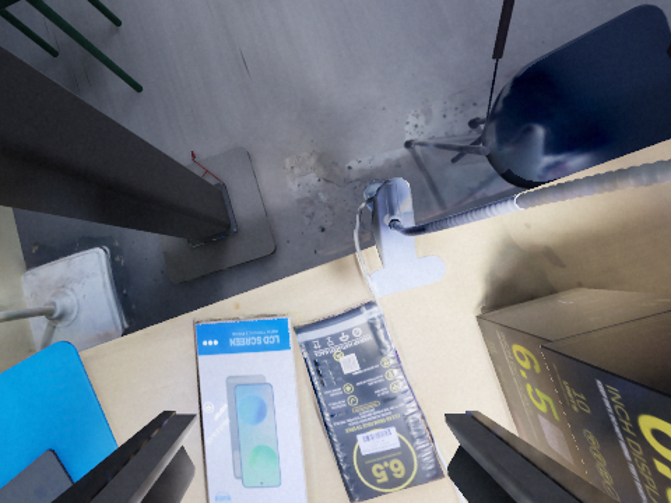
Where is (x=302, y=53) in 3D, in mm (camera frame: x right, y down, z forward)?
(-143, -754, 1087)

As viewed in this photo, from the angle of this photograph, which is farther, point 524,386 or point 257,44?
point 257,44

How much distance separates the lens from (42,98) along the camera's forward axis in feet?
1.132

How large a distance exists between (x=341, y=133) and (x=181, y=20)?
0.821 m

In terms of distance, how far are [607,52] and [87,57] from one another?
1687mm

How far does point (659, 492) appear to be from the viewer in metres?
0.143

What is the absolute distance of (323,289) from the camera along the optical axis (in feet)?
0.949

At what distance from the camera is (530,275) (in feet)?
0.960

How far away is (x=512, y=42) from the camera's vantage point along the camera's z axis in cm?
109.6

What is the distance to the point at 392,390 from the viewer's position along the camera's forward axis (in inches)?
10.83

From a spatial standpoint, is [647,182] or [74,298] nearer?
[647,182]

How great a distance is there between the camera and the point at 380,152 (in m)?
1.070

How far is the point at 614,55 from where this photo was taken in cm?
62.3

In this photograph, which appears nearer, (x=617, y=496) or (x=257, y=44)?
(x=617, y=496)

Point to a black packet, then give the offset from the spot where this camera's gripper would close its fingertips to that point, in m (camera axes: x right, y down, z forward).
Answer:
(372,460), offset (0.038, 0.128, 0.160)

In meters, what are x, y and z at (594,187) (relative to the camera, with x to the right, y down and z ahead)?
(0.096, -0.024, 0.124)

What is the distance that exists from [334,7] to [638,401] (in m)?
1.385

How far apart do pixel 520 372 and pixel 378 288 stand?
4.90 inches
